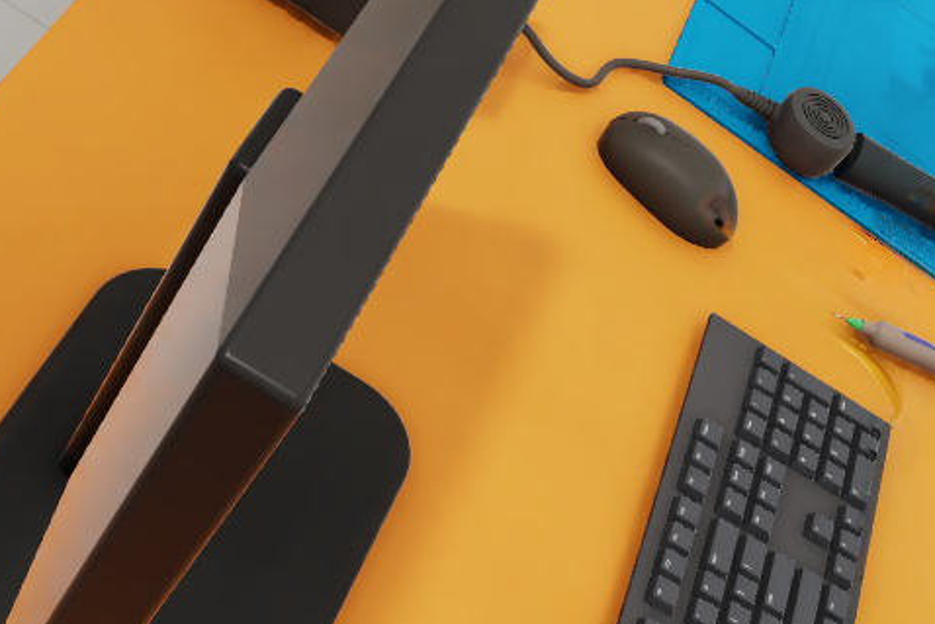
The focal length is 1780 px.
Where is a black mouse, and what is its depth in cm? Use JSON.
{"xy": [669, 155], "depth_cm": 108.8}
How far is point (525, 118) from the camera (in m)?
1.082
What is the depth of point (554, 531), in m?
0.931
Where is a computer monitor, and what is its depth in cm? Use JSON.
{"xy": [149, 566], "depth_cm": 44.8}
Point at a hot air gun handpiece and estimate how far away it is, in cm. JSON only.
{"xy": [826, 139], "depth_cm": 117.8}
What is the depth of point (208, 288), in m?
0.463
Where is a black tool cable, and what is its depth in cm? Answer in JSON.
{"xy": [693, 77], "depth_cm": 116.9}
